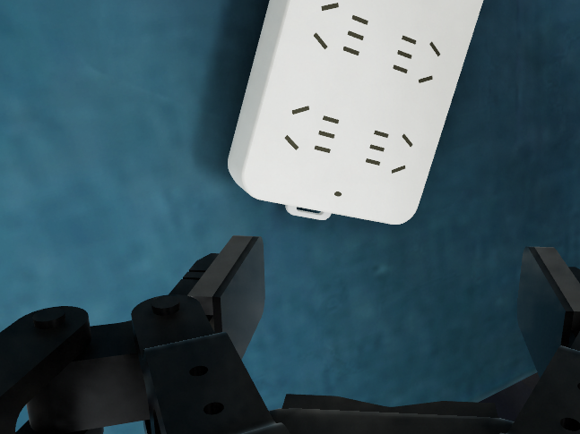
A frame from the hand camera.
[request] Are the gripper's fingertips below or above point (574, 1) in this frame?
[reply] below
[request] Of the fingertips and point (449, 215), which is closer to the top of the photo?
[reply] point (449, 215)
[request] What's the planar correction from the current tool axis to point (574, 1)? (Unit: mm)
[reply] right by 101 and up by 72
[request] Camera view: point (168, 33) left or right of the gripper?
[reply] left
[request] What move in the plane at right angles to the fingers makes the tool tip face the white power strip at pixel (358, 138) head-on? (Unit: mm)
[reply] left by 16 and up by 13
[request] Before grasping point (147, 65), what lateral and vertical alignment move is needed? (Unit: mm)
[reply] left by 100 and up by 45
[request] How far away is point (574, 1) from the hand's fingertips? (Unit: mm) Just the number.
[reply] 253
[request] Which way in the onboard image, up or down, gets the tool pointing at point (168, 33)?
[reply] up
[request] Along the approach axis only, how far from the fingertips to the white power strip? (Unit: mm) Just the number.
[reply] 117
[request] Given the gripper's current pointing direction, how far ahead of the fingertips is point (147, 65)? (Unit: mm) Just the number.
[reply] 101
